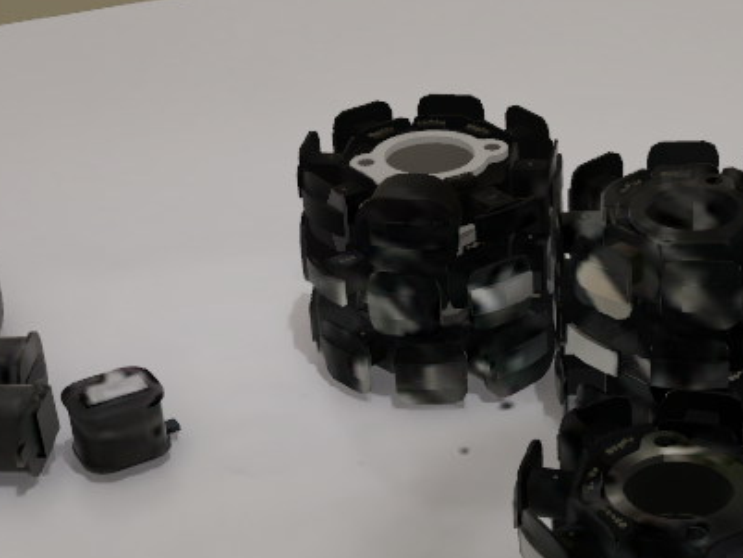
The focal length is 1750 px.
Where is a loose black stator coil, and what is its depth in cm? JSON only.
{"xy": [113, 403], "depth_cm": 52.9}
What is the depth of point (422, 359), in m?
0.557
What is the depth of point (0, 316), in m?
0.615
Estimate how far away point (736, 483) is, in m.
0.451
